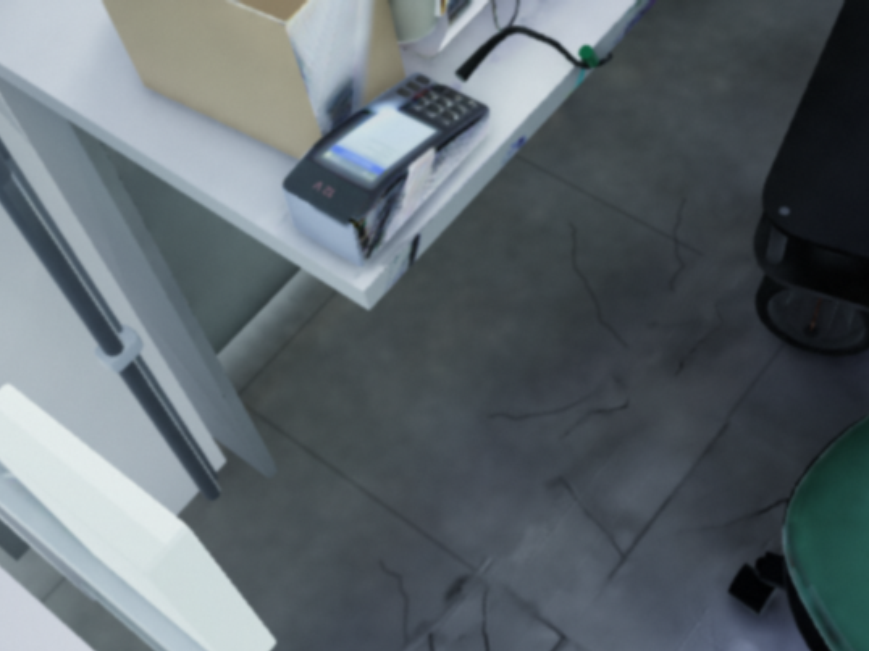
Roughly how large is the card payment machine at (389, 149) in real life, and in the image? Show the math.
Actual size ≈ 16.6 cm
Opposite edges: (310, 236), (448, 86)
Size in the image = √((448 - 310)² + (236 - 86)²) = 204 px
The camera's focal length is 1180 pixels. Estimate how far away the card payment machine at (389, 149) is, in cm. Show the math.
Depth = focal length × actual size / size in the image = 1180 × 16.6 / 204 = 96.0 cm
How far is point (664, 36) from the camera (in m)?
2.12
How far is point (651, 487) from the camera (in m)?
1.69
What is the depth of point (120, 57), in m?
1.05
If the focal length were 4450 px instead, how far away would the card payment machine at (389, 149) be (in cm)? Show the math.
Depth = focal length × actual size / size in the image = 4450 × 16.6 / 204 = 362.1 cm
